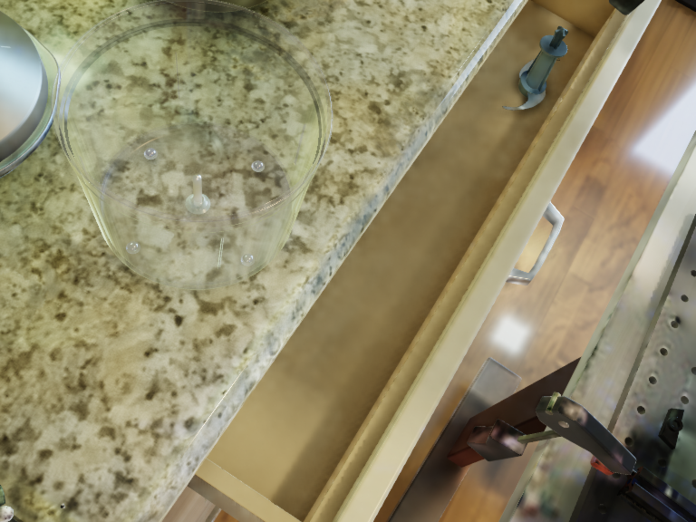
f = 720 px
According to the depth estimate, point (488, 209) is 65.1cm from the camera.
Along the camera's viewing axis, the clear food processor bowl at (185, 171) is 45.1cm out.
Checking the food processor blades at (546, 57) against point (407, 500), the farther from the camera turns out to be point (407, 500).
